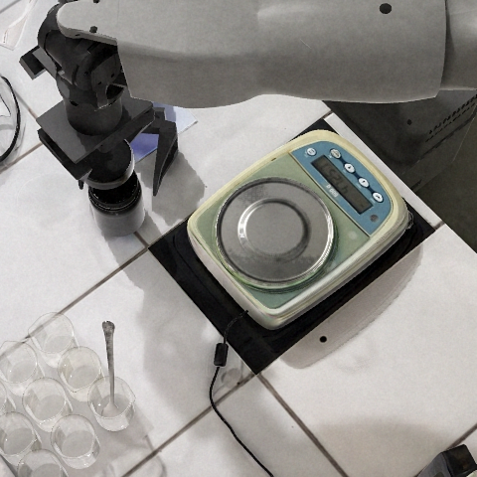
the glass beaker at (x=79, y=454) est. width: 0.047 m.
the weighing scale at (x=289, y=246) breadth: 0.136 m.
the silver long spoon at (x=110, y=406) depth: 1.130 m.
